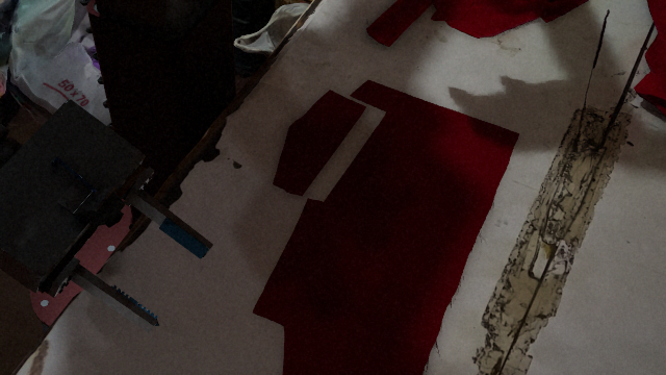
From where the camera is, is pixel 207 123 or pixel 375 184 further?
pixel 207 123

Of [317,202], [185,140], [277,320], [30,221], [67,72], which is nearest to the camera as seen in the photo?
[30,221]

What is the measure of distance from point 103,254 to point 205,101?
17.35 inches

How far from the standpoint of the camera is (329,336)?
91.1cm

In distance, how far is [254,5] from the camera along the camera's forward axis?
207.0 cm

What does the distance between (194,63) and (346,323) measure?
416mm

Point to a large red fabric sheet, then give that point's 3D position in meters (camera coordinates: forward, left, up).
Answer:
(430, 180), at (1.036, -0.111, 0.008)

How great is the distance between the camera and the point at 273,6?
2.133 m

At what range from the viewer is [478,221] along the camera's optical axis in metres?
1.005

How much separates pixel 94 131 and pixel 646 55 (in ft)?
2.405

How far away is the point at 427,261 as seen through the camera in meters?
0.970

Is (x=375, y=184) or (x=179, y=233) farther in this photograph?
(x=375, y=184)

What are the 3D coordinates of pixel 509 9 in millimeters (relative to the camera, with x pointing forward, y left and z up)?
(1214, -236, 237)

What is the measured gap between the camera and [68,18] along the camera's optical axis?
76.66 inches

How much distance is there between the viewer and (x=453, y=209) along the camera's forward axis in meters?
1.013

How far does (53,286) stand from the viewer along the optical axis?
737mm

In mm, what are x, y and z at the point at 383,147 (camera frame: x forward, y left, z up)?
(1061, -59, 47)

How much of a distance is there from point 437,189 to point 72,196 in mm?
434
